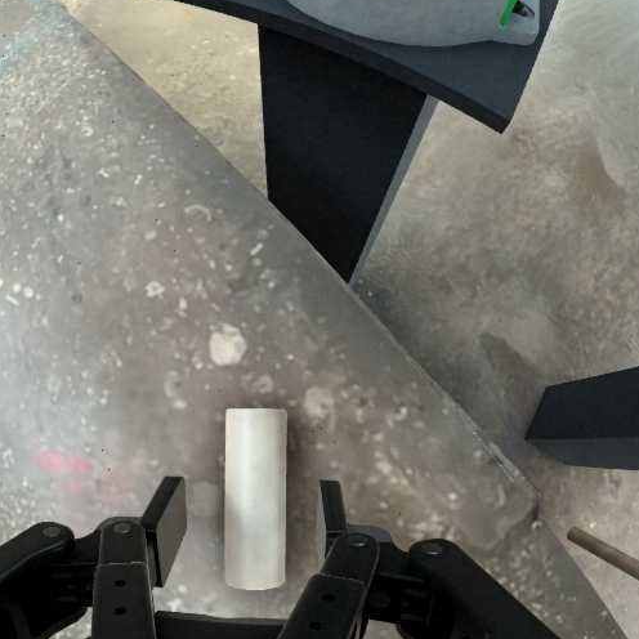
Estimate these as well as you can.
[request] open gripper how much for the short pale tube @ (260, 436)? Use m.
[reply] 0.021 m.
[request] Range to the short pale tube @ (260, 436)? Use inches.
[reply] 6.4 in.
